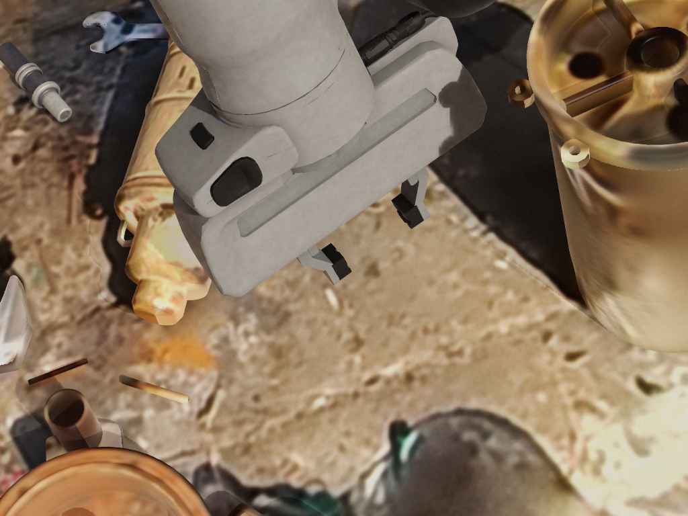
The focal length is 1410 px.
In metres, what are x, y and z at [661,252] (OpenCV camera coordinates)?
(0.187, -0.003, 0.833)

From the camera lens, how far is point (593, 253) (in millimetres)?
876

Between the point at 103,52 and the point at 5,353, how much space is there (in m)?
0.264

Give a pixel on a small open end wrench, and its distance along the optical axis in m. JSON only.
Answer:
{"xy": [122, 35], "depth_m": 1.092}

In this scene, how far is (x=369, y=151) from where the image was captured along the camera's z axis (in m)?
0.845

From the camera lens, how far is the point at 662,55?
79.0 centimetres

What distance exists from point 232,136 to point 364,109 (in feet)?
0.253

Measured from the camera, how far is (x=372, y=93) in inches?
32.04

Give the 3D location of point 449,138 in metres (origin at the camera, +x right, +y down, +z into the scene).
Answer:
(0.065, -0.074, 0.869)

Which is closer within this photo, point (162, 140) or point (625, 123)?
point (625, 123)

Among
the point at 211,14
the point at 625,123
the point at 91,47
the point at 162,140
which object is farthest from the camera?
the point at 91,47

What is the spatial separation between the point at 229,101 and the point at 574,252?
0.267 m

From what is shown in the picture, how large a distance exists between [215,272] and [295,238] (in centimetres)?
5.4

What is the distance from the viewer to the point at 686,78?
0.769 metres

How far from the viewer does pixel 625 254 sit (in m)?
0.848

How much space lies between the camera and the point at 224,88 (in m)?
0.770

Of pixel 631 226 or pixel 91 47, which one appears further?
pixel 91 47

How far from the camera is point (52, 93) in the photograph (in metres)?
1.054

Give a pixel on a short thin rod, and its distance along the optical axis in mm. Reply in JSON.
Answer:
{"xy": [152, 390], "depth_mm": 954}
